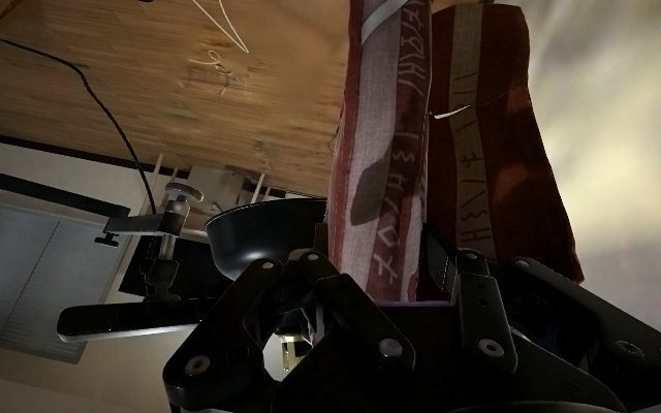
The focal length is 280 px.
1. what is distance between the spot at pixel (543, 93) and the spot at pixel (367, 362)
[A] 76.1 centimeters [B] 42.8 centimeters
[A]
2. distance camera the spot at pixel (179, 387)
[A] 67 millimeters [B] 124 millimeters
[A]
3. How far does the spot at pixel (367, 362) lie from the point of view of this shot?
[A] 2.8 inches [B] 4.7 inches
[A]
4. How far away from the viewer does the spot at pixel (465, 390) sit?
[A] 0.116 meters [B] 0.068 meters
[B]
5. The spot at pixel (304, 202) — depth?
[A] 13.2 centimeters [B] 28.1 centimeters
[B]
